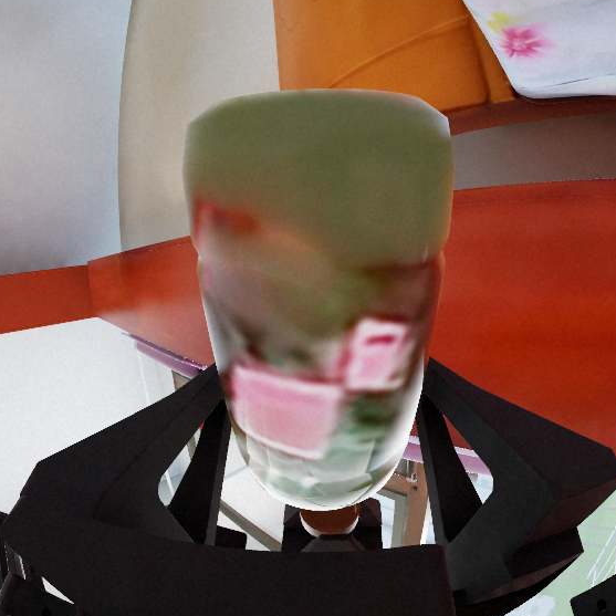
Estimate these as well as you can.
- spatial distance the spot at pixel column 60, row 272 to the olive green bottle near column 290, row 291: 72in
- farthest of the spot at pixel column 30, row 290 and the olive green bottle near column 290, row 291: the spot at pixel column 30, row 290
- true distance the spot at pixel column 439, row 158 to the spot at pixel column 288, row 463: 3in
